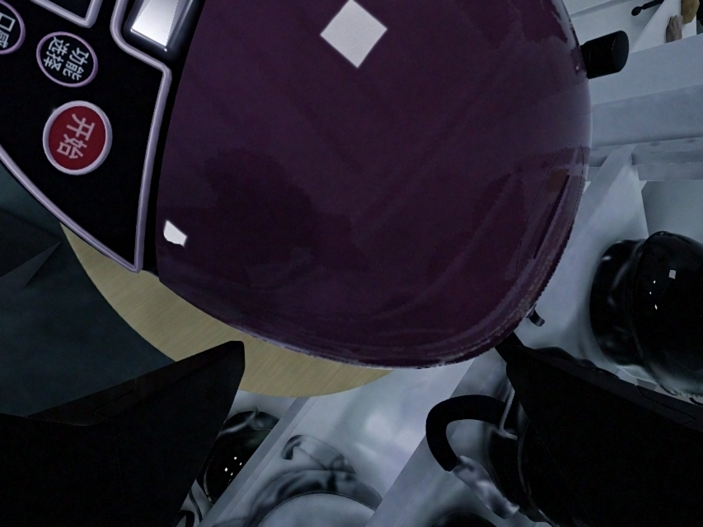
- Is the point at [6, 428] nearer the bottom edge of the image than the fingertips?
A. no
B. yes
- B
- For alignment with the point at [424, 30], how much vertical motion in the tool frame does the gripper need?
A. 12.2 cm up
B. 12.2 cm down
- A
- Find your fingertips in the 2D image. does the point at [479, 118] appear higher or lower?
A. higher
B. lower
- A
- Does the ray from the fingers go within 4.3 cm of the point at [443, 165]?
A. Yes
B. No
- B
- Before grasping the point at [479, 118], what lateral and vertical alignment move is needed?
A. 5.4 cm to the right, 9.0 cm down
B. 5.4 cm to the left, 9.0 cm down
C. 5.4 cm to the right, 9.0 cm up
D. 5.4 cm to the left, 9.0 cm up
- C
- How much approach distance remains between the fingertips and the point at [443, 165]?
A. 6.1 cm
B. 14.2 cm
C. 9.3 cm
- A
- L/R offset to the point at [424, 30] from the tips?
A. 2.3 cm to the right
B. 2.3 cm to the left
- A
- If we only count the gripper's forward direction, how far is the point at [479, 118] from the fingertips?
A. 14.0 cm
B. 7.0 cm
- B
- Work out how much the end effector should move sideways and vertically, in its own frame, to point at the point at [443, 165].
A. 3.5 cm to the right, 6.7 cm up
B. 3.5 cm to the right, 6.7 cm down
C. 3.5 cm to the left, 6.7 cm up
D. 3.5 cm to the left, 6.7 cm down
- A
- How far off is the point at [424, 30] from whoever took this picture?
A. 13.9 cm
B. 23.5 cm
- A
